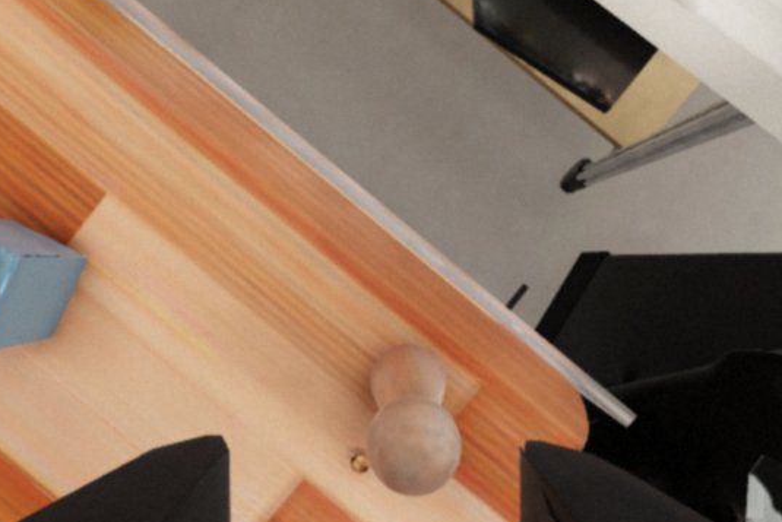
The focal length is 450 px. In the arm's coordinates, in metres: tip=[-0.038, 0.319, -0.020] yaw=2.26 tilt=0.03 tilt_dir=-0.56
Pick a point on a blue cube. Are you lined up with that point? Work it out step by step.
Blue cube: pixel (48, 285)
Going straight down, the gripper lands at: (378, 458)
Error right in the picture ~ -0.101 m
Error up in the picture ~ 0.031 m
Picture right, in the arm's axes = (cos(yaw), sin(yaw)) = (cos(2.26), sin(2.26)) = (-0.636, 0.772)
Picture up, in the arm's axes = (-sin(yaw), cos(yaw)) = (-0.772, -0.636)
Move = error right * picture right + error up * picture up = -0.101 * (-0.636, 0.772) + 0.031 * (-0.772, -0.636) = (0.040, -0.098) m
Goal = tip + move = (-0.038, 0.319) + (0.040, -0.098) = (0.002, 0.221) m
Length of the move = sqrt(0.040**2 + (-0.098)**2) = 0.106 m
Lined up (within 0.02 m)? 0.106 >= 0.02, so no
